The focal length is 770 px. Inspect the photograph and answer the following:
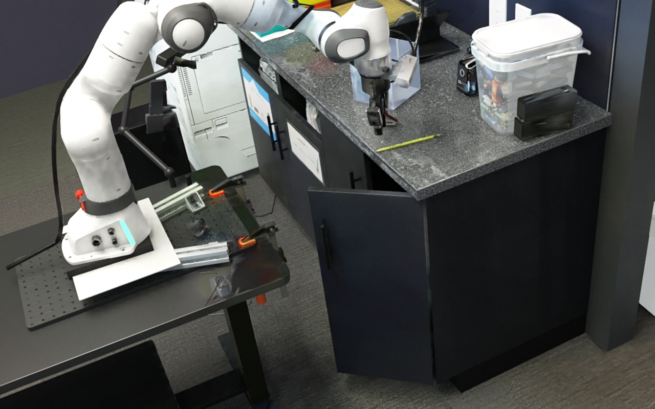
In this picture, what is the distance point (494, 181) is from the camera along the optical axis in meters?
2.058

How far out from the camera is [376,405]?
8.126 ft

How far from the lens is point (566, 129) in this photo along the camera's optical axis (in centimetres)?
206.9

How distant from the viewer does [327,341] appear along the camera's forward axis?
2.733m

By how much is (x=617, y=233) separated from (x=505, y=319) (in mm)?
423

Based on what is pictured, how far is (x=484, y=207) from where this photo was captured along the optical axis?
2091mm

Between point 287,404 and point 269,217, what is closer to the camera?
point 287,404

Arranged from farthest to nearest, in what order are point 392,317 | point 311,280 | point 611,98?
point 311,280 > point 392,317 > point 611,98

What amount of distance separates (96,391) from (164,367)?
17.25 inches

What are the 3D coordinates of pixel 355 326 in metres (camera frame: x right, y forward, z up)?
(0.085, 2.321, -0.367)

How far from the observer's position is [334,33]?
1835mm

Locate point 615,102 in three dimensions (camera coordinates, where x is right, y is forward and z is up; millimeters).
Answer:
(779, 2084, 276)

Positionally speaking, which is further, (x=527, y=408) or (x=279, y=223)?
(x=279, y=223)

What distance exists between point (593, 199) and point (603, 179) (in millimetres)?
69

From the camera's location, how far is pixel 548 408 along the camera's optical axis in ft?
7.837

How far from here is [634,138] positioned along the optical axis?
2.068m

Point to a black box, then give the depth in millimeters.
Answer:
(527, 107), 1991 millimeters

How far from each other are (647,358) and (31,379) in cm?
187.2

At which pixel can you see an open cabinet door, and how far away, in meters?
(362, 247), 2.127 meters
